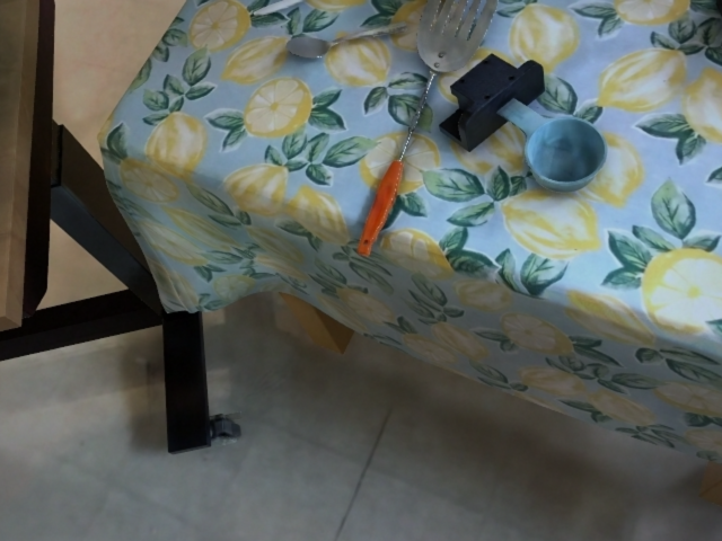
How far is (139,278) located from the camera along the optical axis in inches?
49.08

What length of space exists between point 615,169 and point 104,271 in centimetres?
127.6

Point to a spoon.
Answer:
(305,49)

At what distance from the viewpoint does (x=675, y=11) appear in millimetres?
734

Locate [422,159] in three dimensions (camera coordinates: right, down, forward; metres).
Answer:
(0.060, -0.109, 0.715)

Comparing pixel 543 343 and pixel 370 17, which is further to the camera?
pixel 370 17

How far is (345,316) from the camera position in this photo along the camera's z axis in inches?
37.42

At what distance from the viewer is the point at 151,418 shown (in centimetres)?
147.0

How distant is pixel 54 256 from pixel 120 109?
3.251 feet

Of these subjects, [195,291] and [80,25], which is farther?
[80,25]

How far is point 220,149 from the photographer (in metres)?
0.77

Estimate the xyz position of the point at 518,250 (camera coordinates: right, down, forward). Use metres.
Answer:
(0.141, -0.018, 0.654)

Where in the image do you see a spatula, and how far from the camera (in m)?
(437,51), 0.752 m

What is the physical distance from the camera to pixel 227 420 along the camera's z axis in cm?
136.3

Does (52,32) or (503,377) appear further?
(52,32)

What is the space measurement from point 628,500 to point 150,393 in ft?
3.06

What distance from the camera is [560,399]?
85.1 cm

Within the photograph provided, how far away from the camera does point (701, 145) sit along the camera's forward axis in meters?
0.67

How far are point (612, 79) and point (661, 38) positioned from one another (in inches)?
2.64
